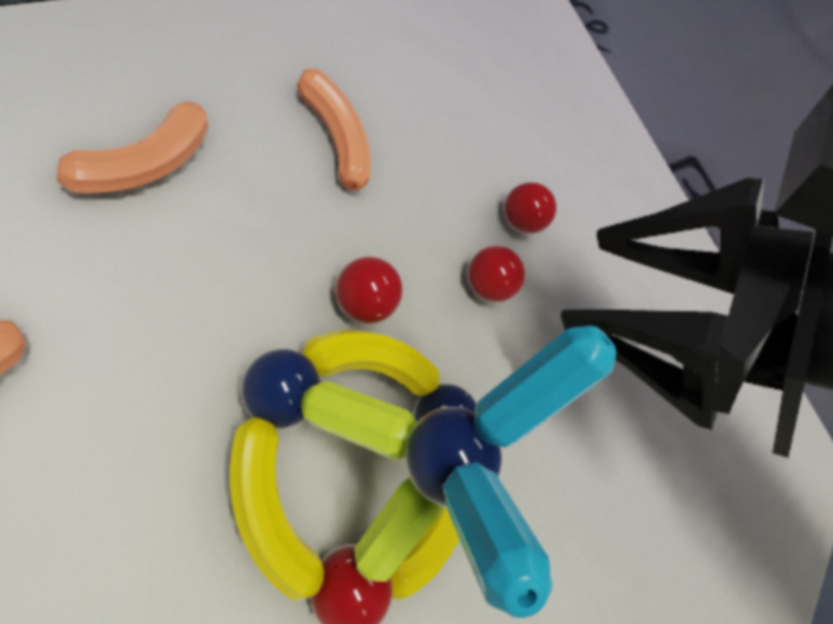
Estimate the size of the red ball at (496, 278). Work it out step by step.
True size ≈ 3.4 cm
Opposite edges: (496, 245), (496, 303)
Size in pixels = 303 − 245 = 58 px
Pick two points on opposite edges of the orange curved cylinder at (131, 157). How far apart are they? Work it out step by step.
True size ≈ 7.1 cm
Opposite edges: (64, 187), (208, 123)
Size in pixels = √((208 − 64)² + (187 − 123)²) = 158 px
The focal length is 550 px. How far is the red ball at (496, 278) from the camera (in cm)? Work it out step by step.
Depth = focal length × true size ÷ size in pixels = 550 × 3.4 ÷ 58 = 32.2 cm
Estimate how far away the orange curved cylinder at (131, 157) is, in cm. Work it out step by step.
Depth = focal length × true size ÷ size in pixels = 550 × 7.1 ÷ 158 = 24.7 cm
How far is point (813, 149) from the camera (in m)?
0.171
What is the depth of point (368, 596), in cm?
22.4
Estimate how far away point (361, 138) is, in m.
0.318
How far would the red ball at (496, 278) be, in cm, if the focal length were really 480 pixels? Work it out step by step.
Depth = focal length × true size ÷ size in pixels = 480 × 3.4 ÷ 58 = 28.1 cm
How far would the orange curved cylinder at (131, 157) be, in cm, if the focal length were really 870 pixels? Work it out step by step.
Depth = focal length × true size ÷ size in pixels = 870 × 7.1 ÷ 158 = 39.1 cm
